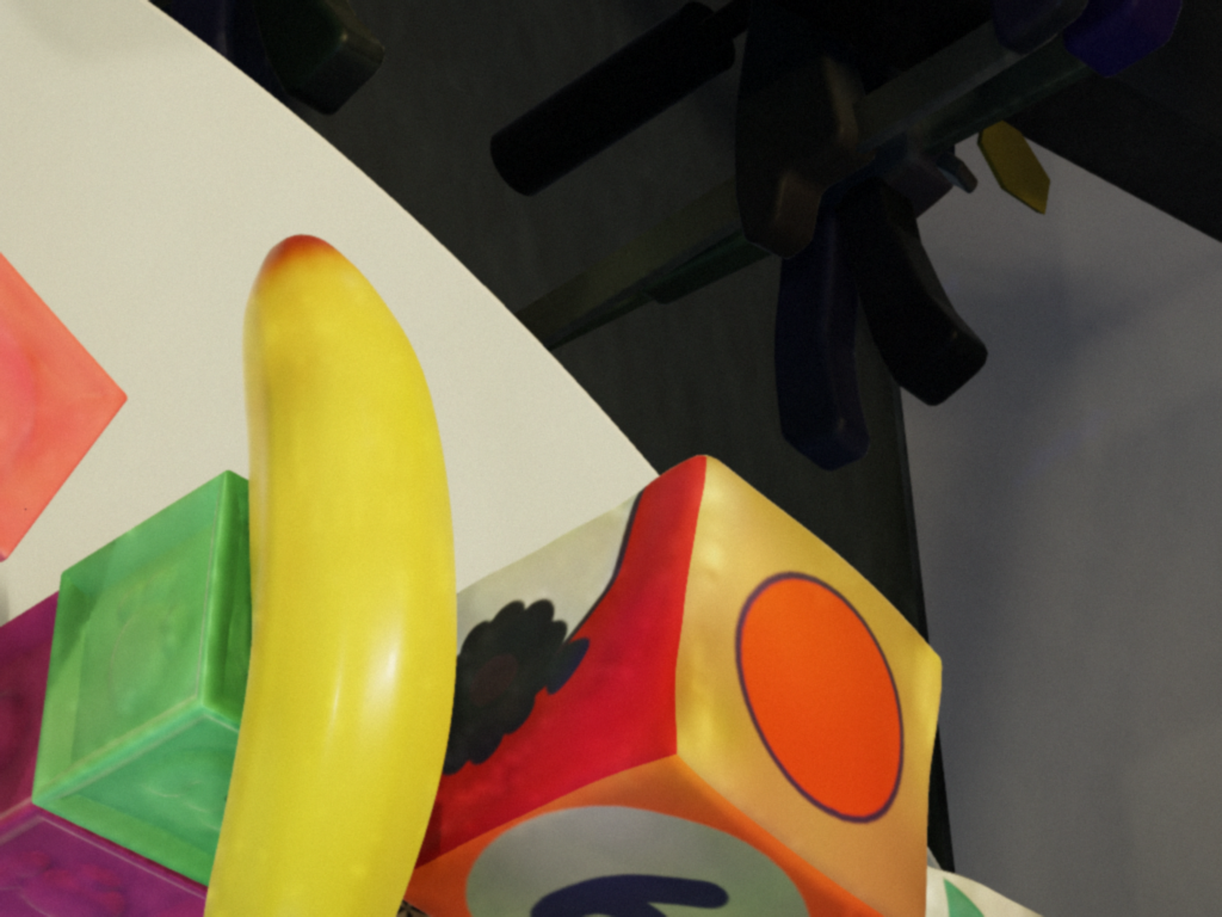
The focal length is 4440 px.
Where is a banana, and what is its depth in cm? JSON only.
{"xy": [326, 757], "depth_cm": 80.0}
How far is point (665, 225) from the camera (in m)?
1.337
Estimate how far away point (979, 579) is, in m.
2.449
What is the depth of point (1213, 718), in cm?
229.5
